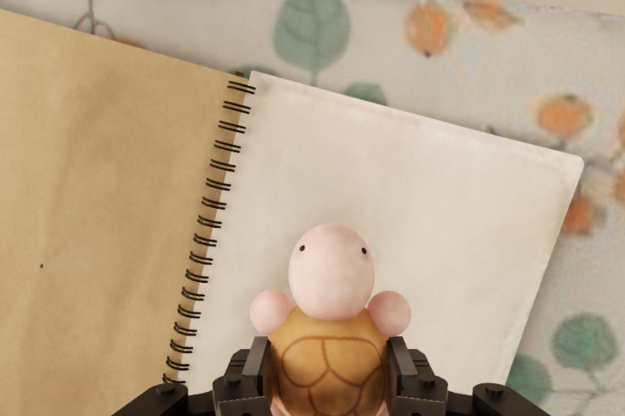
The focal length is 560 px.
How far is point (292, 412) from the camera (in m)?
0.19
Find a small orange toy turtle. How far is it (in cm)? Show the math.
Location: (340, 374)
Opposite edges: (250, 316), (386, 345)
Apparent size = sqrt((386 - 250)^2 + (345 - 316)^2) = 139 px
True size ≈ 4.9 cm
Distance from the camera = focal length * true size / apparent size = 560 * 4.9 / 139 = 19.7 cm
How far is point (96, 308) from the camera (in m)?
0.26
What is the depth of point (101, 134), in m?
0.24
